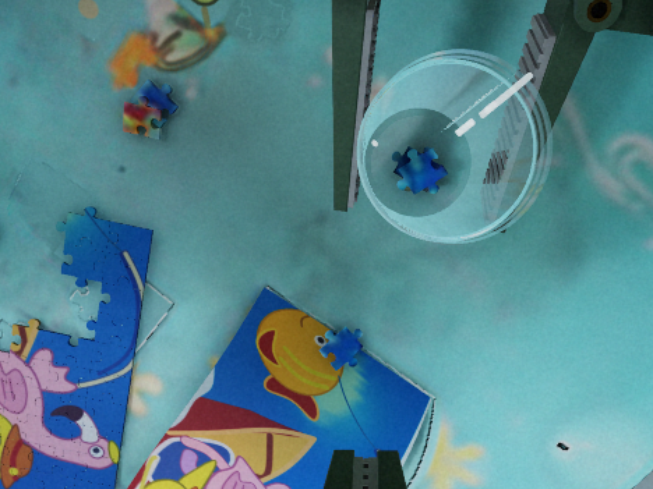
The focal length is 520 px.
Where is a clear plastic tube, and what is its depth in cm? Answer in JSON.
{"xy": [475, 114], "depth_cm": 19.1}
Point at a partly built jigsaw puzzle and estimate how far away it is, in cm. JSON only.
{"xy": [29, 385], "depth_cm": 26.2}
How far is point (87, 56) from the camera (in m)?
0.238
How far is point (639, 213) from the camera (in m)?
0.250
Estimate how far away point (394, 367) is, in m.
0.263
